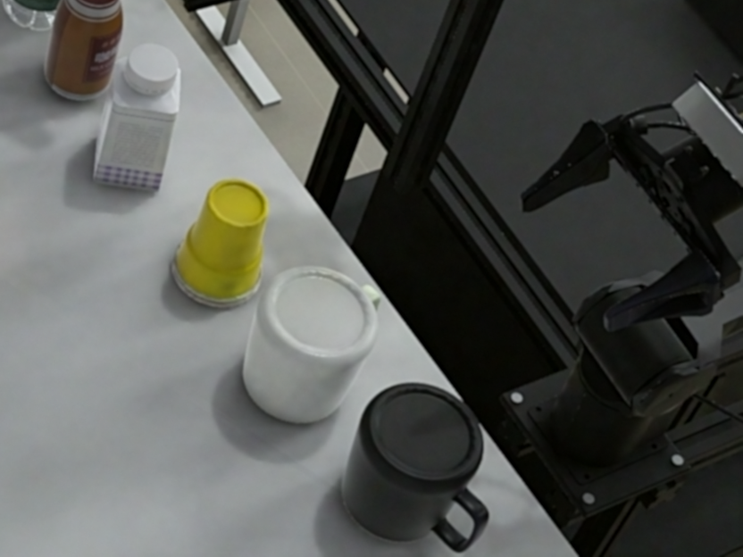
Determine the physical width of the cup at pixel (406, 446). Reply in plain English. Looks like 0.09 m.
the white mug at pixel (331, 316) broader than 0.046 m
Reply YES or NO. YES
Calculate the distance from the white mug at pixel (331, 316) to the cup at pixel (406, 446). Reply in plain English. That's roughly 0.12 m.
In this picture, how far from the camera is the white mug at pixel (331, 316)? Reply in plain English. Somewhere near 1.60 m.
